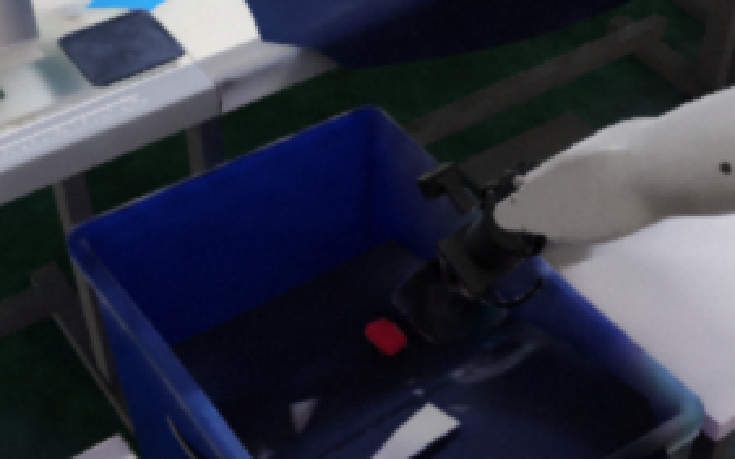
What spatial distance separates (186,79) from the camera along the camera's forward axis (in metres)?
1.200

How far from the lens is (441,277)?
1.437 m

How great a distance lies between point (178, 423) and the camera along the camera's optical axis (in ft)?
4.578

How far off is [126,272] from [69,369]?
40.5 cm

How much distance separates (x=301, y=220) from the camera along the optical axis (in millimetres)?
1625

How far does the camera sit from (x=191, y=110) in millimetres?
1194

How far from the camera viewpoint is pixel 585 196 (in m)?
1.116

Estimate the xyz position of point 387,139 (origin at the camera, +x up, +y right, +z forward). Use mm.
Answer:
(113, 25, 1565)

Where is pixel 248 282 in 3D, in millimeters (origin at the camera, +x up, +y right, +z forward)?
(-71, -156, 1638)

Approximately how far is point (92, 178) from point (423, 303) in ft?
2.958

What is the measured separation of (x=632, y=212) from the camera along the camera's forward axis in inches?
42.84

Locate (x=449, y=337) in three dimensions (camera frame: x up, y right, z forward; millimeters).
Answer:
(-125, 95, 1428)

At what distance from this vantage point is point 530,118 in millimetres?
2255

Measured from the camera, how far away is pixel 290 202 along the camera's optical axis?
1.593 metres

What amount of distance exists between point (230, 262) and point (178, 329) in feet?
0.374
